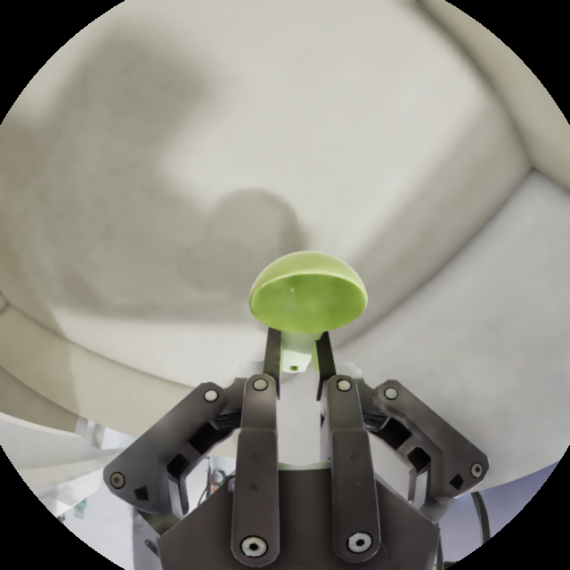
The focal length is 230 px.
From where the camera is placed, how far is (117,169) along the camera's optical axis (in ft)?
0.259

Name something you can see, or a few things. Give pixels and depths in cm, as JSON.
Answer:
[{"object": "green scoop", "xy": [316, 298], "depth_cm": 9.8}]

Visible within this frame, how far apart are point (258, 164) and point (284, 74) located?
4.0 centimetres

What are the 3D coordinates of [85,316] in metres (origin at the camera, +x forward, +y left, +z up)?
(0.174, 0.214, -0.034)

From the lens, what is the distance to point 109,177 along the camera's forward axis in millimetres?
81

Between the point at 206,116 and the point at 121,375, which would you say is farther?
the point at 121,375

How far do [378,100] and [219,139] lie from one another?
0.067 meters

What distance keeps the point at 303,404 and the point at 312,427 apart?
0.031 meters

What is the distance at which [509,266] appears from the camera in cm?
7.9

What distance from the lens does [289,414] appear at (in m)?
0.229

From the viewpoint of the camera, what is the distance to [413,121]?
6.6 cm

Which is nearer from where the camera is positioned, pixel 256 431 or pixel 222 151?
pixel 256 431

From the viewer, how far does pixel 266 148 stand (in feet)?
0.263

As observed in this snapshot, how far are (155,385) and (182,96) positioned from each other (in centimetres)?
34.2

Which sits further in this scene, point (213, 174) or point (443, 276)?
point (443, 276)

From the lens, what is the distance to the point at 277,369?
88 millimetres

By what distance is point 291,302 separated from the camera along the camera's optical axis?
0.098 m

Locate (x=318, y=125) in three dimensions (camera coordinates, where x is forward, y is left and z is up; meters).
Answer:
(0.073, -0.013, 0.063)
